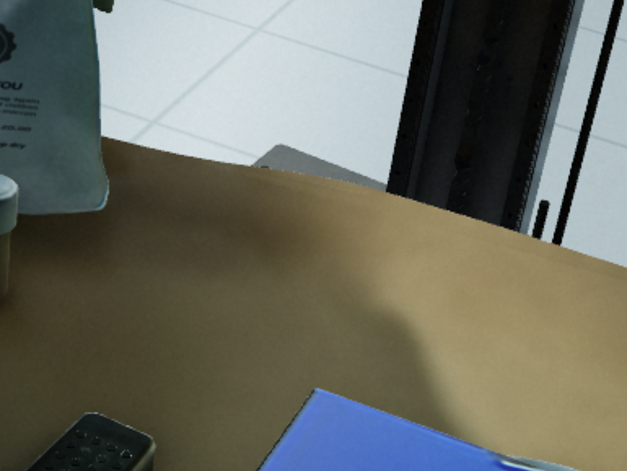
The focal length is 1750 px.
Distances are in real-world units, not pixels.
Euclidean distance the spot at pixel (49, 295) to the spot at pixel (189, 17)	6.8 ft
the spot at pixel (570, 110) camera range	9.7 ft
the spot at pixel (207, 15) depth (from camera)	10.0 ft
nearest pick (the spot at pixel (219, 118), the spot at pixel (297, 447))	the spot at pixel (297, 447)
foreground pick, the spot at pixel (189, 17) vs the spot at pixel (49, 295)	the spot at pixel (49, 295)
